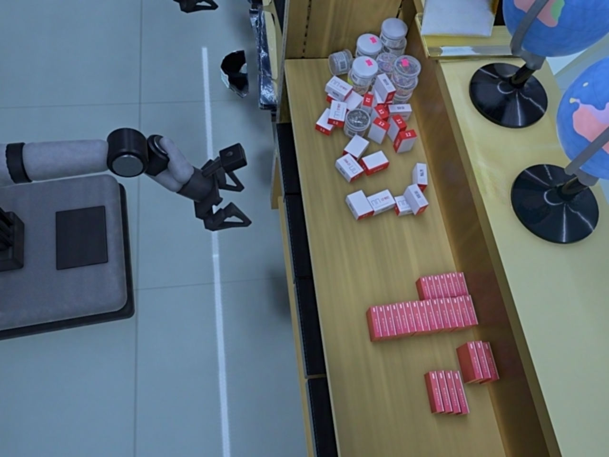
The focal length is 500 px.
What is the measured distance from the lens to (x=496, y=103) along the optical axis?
30.31 inches

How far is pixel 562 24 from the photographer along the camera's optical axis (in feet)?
2.024

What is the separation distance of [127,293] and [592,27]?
1.417m

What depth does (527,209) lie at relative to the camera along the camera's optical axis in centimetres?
69.7

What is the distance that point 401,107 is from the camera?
1.139 meters

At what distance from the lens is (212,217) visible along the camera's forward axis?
91.4 centimetres

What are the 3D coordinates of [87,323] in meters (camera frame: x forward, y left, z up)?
(1.570, 0.675, -0.296)

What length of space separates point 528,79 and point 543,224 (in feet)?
0.841

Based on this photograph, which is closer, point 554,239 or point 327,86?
point 554,239

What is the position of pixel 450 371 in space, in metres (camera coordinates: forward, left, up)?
(0.897, -0.260, -0.254)

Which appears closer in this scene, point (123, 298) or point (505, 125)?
point (505, 125)

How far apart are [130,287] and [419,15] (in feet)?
3.969

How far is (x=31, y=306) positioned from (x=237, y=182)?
2.860 feet

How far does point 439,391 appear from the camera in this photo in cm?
88.0

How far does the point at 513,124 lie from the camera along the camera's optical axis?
764mm

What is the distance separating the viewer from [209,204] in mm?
891

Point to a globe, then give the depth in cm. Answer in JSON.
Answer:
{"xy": [574, 209], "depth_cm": 69.3}

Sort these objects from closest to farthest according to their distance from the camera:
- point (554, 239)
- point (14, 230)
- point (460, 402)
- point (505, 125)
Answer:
point (554, 239), point (505, 125), point (460, 402), point (14, 230)
